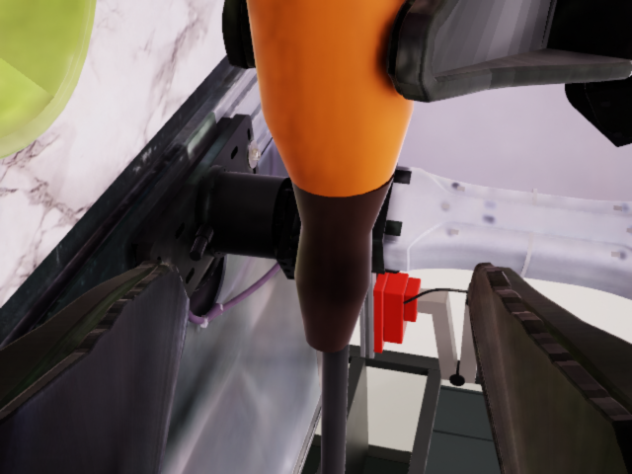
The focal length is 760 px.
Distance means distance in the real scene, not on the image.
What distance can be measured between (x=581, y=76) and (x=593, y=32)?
0.91 inches

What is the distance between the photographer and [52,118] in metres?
0.270

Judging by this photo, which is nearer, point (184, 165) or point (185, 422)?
point (184, 165)

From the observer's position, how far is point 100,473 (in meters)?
0.107

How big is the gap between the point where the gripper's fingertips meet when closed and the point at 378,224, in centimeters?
35.8

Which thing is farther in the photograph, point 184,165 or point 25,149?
point 184,165

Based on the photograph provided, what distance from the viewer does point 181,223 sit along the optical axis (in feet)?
1.741

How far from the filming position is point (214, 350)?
2.189 ft

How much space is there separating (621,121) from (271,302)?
55.1cm

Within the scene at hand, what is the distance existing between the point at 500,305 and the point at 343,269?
3.4 cm

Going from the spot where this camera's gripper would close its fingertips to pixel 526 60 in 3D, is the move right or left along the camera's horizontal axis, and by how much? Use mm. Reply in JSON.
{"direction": "right", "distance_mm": 41}

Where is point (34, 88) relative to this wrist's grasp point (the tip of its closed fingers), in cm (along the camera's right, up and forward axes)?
(-10.3, 5.8, 13.0)

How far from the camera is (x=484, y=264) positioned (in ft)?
0.473

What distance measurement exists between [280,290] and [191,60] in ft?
1.110

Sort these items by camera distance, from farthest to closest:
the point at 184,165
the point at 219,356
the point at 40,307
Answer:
the point at 219,356, the point at 184,165, the point at 40,307

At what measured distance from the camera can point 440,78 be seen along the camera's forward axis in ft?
0.390

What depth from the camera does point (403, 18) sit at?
4.43 inches

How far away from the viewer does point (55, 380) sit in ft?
0.303

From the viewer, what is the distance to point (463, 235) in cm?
49.4

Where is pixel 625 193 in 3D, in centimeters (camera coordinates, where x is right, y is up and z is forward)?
(34.0, 4.8, 83.0)

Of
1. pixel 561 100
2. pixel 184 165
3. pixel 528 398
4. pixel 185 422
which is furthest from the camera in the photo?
pixel 561 100

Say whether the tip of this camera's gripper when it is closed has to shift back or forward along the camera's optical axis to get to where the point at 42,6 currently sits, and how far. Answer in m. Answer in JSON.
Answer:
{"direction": "forward", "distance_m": 0.141}

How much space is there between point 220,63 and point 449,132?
30.4 cm

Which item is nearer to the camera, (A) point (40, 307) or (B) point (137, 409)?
(B) point (137, 409)

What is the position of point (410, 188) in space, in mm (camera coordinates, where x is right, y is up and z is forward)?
(64, 33, 511)

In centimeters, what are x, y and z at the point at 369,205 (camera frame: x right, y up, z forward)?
(1.0, 0.6, 13.8)

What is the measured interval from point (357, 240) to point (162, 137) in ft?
1.444
